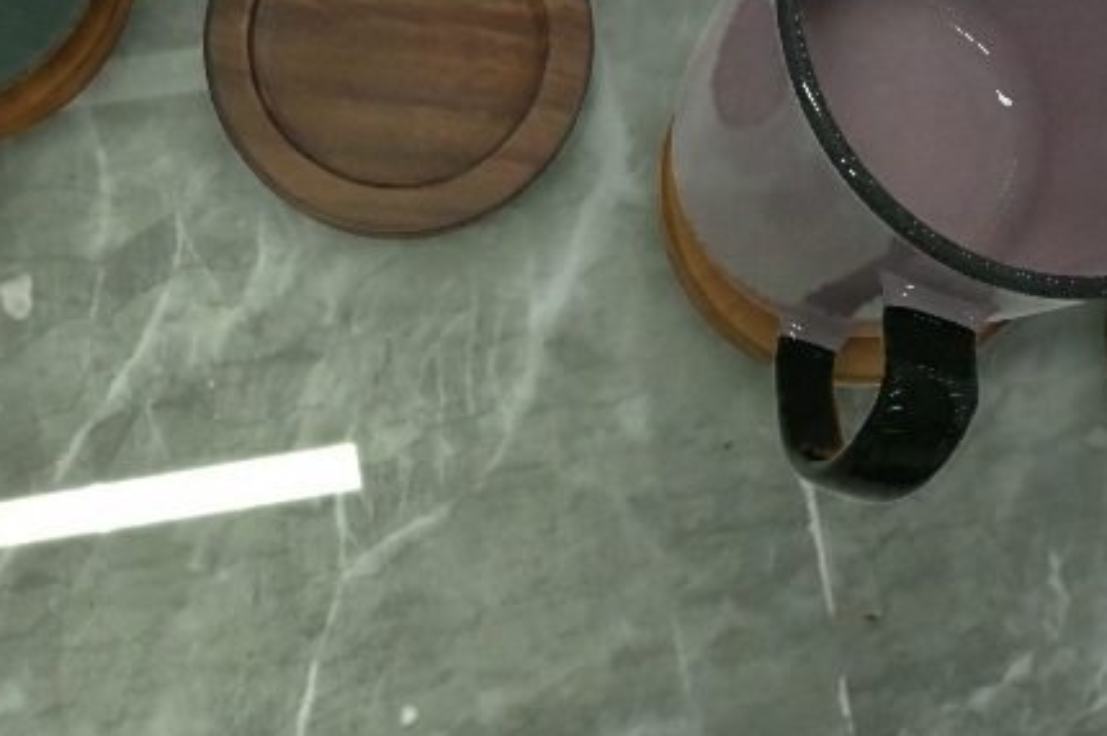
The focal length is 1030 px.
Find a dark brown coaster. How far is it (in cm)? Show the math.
Position in the image: (408, 96)
Edges: (203, 45), (594, 45)
Span in the image = 594 − 203 = 391 px
Real span ≈ 9.1 cm
Distance from the camera = focal length × real span / span in the image = 1030 × 9.1 / 391 = 24.0 cm
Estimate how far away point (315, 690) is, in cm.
24.0
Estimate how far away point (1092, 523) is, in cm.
24.1
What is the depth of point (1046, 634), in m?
0.24
